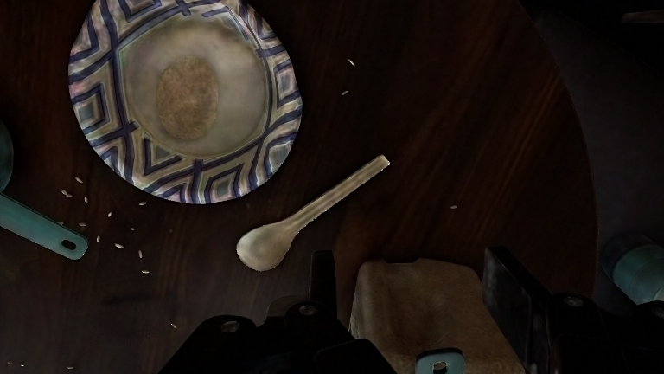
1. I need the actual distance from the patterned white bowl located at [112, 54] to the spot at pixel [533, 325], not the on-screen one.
303 millimeters
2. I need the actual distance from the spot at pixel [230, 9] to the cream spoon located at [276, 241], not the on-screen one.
183 millimeters
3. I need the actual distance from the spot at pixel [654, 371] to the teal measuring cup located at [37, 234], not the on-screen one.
357 millimeters
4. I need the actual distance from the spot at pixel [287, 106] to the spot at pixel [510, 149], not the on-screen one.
172 millimeters
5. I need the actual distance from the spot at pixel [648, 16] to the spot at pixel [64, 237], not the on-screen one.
1437 millimeters
